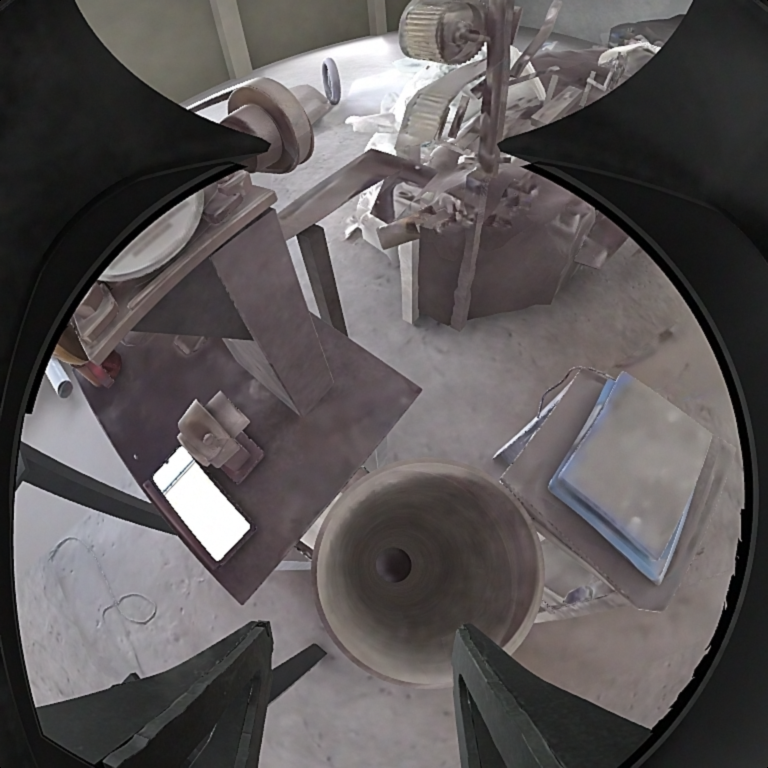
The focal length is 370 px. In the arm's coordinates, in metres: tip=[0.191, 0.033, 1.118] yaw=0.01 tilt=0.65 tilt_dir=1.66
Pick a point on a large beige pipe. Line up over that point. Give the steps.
Large beige pipe: pixel (468, 566)
Spot straight below the gripper: (403, 580)
Gap right in the picture ≈ 0.065 m
Gap up in the picture ≈ 0.024 m
Picture right, in the arm's axes = (cos(yaw), sin(yaw)) = (cos(0.01), sin(0.01)) = (1.000, 0.010)
Picture up, in the arm's axes = (-sin(yaw), cos(yaw)) = (-0.010, 1.000)
Move = gap right × picture right + gap up × picture up = 0.065 × (1.000, 0.010) + 0.024 × (-0.010, 1.000) = (0.065, 0.025) m
New position = tip + move = (0.191, 0.033) + (0.065, 0.025) = (0.256, 0.058) m
Distance to move = √(0.065² + 0.025²) = 0.070 m
Lined up before the move (within 0.02 m)? 0.070 ≥ 0.02, so no
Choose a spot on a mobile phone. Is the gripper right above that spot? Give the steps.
Mobile phone: pixel (191, 493)
Spot straight below the gripper: (403, 580)
Gap right in the picture ≈ -0.270 m
Gap up in the picture ≈ 0.108 m
Picture right, in the arm's axes = (cos(yaw), sin(yaw)) = (cos(0.01), sin(0.01)) = (1.000, 0.010)
Picture up, in the arm's axes = (-sin(yaw), cos(yaw)) = (-0.010, 1.000)
Move = gap right × picture right + gap up × picture up = -0.270 × (1.000, 0.010) + 0.108 × (-0.010, 1.000) = (-0.271, 0.105) m
New position = tip + move = (0.191, 0.033) + (-0.271, 0.105) = (-0.080, 0.138) m
Distance to move = √((-0.271)² + 0.105²) = 0.291 m
Lined up (within 0.02 m)? 0.291 ≥ 0.02, so no
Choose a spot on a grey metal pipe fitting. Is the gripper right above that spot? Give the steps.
Grey metal pipe fitting: pixel (210, 443)
Spot straight below the gripper: (403, 580)
Gap right in the picture ≈ -0.181 m
Gap up in the picture ≈ 0.137 m
Picture right, in the arm's axes = (cos(yaw), sin(yaw)) = (cos(0.01), sin(0.01)) = (1.000, 0.010)
Picture up, in the arm's axes = (-sin(yaw), cos(yaw)) = (-0.010, 1.000)
Move = gap right × picture right + gap up × picture up = -0.181 × (1.000, 0.010) + 0.137 × (-0.010, 1.000) = (-0.182, 0.135) m
New position = tip + move = (0.191, 0.033) + (-0.182, 0.135) = (0.009, 0.168) m
Distance to move = √((-0.182)² + 0.135²) = 0.227 m
Lined up (within 0.02 m)? 0.227 ≥ 0.02, so no
